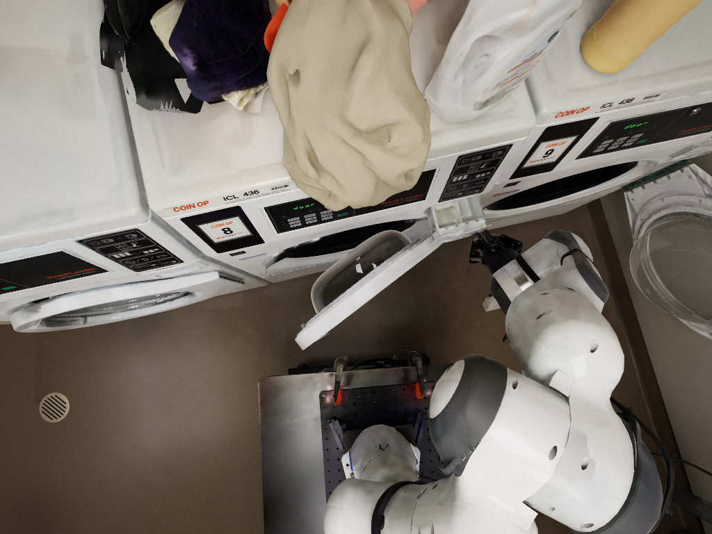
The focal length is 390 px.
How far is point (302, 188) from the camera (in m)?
0.65
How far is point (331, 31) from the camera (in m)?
0.50
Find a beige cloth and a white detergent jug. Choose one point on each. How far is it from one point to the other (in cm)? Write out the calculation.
Beige cloth: pixel (381, 146), depth ~ 52.8 cm
White detergent jug: pixel (473, 55), depth ~ 53.9 cm
Gap in the image plane ~ 18.4 cm
Depth gap = 53.9 - 52.8 = 1.1 cm
Straight-line distance = sqrt(gap in the image plane**2 + depth gap**2) = sqrt(18.4**2 + 1.1**2) = 18.4 cm
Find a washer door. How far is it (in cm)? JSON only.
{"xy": [384, 266], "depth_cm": 97.4}
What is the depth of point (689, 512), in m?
1.67
